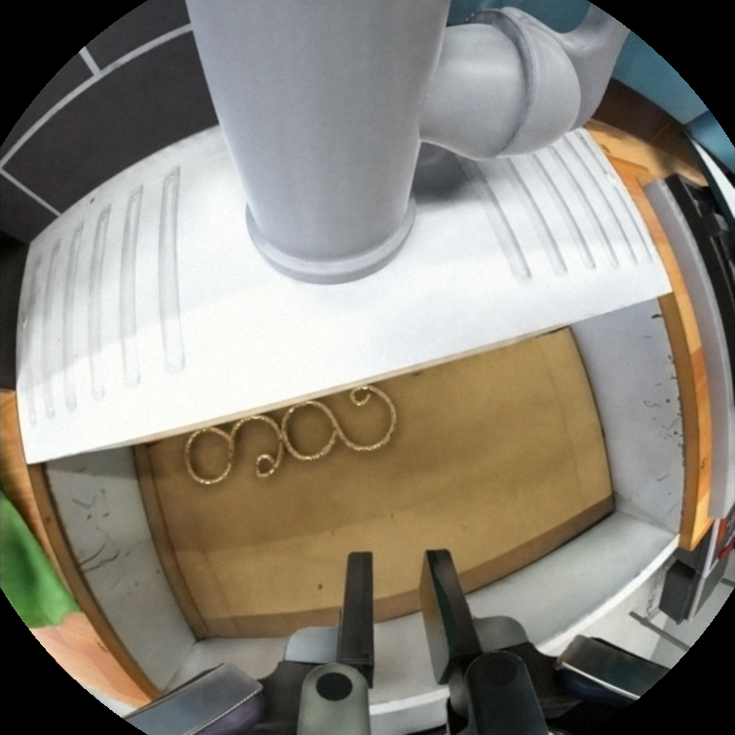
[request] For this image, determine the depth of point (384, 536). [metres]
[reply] 0.15 metres
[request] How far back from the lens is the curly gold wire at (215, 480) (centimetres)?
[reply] 16 centimetres
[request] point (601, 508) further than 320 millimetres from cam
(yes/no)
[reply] no
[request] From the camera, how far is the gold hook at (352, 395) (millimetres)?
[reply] 172 millimetres
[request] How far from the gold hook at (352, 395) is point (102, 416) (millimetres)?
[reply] 130 millimetres
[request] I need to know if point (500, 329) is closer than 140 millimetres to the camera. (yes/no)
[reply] yes
